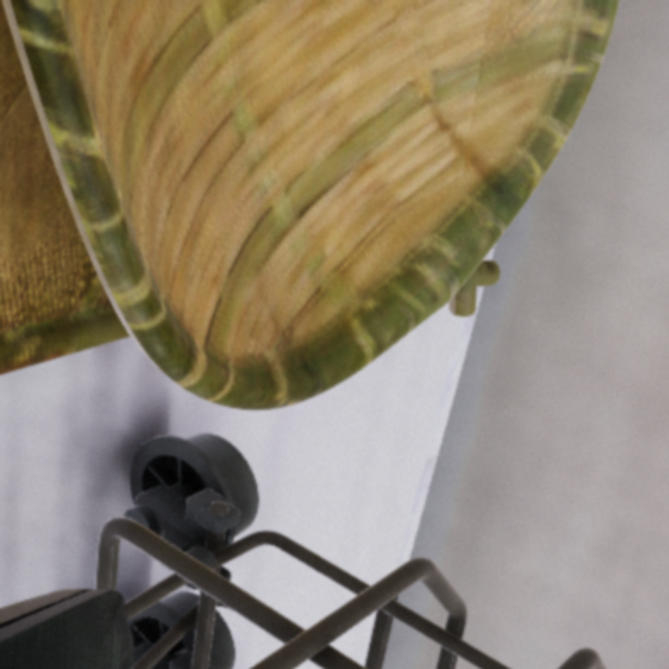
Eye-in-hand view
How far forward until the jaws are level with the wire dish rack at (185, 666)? About 10.8 centimeters.
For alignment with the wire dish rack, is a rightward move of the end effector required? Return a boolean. False
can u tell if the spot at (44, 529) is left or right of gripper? Left!
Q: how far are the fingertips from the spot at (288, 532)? About 29.3 centimeters.
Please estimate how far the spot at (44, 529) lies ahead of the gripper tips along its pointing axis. About 12.2 centimeters along the axis.
